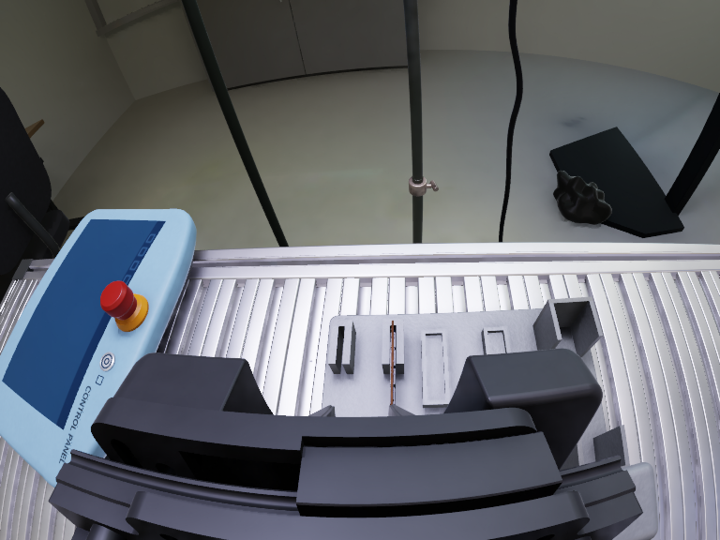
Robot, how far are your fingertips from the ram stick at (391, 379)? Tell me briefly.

Roughly 7.1cm.

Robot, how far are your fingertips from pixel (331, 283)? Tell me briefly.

Roughly 17.3cm.

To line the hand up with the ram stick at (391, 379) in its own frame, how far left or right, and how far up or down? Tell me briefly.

Move the gripper 1.9cm right and 3.6cm down.

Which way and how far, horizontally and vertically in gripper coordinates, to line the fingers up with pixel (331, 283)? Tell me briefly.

Go 2.6cm left and 2.9cm down.

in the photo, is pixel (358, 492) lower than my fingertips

Yes.

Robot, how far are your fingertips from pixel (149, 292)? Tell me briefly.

Roughly 22.7cm.

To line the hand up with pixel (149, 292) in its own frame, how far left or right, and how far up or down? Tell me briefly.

Shift 18.5cm left and 1.9cm down.

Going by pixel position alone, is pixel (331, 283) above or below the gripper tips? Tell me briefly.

In the 2D image, pixel (331, 283) is above the gripper tips.

